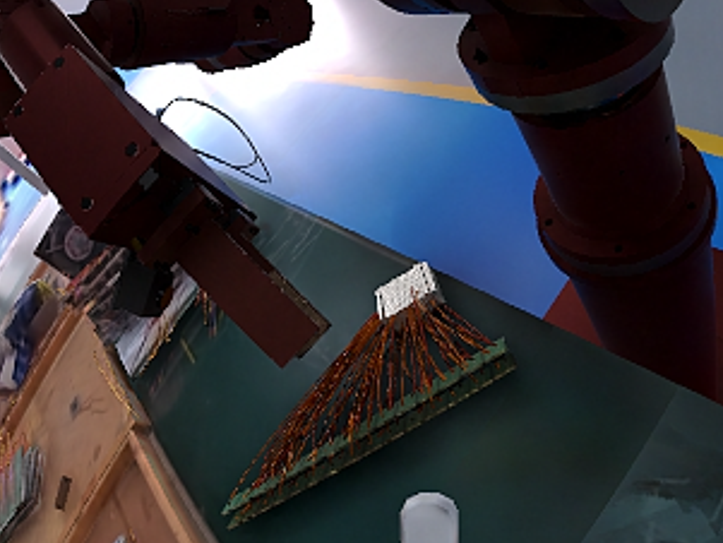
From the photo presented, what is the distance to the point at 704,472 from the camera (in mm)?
242

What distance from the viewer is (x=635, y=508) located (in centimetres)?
25.5

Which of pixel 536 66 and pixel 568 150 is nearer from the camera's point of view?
pixel 536 66

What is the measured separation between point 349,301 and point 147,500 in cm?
30.0

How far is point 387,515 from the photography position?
0.347 meters

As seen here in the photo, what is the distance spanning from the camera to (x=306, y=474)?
0.394 m

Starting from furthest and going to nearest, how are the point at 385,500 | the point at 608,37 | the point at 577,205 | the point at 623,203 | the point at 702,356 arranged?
the point at 702,356 → the point at 385,500 → the point at 577,205 → the point at 623,203 → the point at 608,37

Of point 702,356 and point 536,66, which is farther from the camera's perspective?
point 702,356

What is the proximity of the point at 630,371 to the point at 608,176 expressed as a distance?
124mm

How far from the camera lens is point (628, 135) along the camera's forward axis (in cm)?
26.6

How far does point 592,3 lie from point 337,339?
13.75 inches

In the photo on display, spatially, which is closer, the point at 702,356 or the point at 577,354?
the point at 577,354

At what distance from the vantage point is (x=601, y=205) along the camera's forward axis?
1.028ft

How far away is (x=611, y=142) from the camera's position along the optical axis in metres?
0.270

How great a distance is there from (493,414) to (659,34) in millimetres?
257

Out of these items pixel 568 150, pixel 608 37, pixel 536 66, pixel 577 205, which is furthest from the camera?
pixel 577 205

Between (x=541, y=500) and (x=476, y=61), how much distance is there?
0.854ft

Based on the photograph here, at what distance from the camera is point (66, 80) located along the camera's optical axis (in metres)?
0.186

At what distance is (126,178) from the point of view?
0.593 ft

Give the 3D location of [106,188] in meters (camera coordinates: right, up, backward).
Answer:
(-0.094, 0.031, -0.181)

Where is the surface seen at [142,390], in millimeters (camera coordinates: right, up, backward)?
(-274, -140, -619)

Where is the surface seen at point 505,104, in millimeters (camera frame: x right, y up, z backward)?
(74, 90, -268)

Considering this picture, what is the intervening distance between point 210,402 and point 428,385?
270 mm
